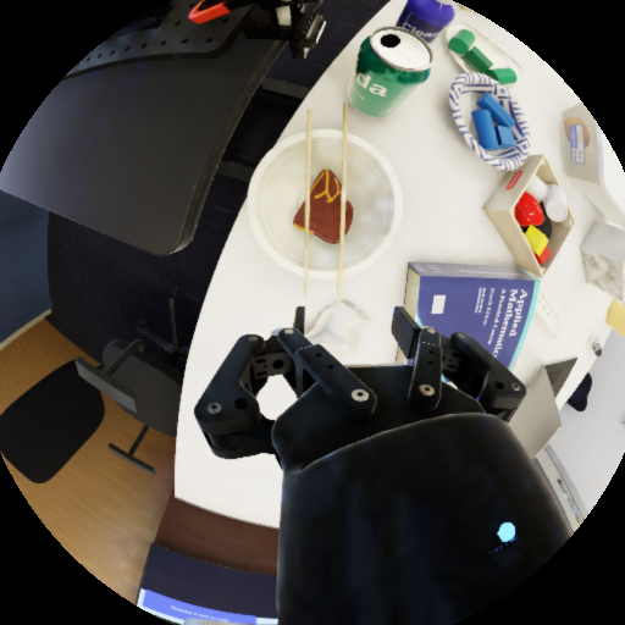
The camera is separated from the patterned bowl @ <515, 156> by 0.187m.
The vector from the green soda can @ <391, 57> to the small wooden box @ <505, 194> has a length of 0.230m.
By my estimate, the small wooden box @ <505, 194> is 0.212m from the camera.
The z-distance from the camera to the green soda can @ <391, 57> is 0.100m.
The distance from the camera to the blue cylindrical block @ <486, 138> is 0.187m.
Of the two, pixel <232, 515> and pixel <117, 311>, the farther is pixel <117, 311>.
Out of pixel <396, 303> and pixel <109, 307>, closest to the camera is pixel <396, 303>.
